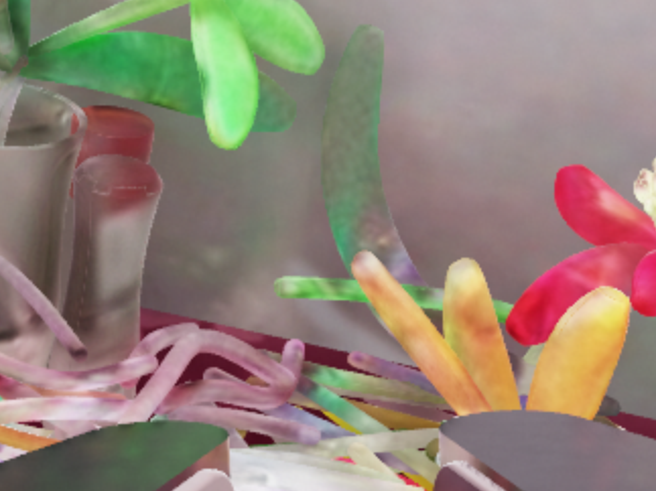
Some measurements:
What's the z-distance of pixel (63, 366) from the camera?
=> around 18.5 inches
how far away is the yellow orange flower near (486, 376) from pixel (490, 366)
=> around 0.1 inches
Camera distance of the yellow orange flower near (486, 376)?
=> around 14.6 inches
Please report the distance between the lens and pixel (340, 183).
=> around 18.7 inches
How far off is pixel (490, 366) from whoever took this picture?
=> around 14.6 inches
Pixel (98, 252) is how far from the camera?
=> around 17.8 inches
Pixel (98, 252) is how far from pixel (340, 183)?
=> around 3.2 inches
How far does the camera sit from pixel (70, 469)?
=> around 7.2 inches
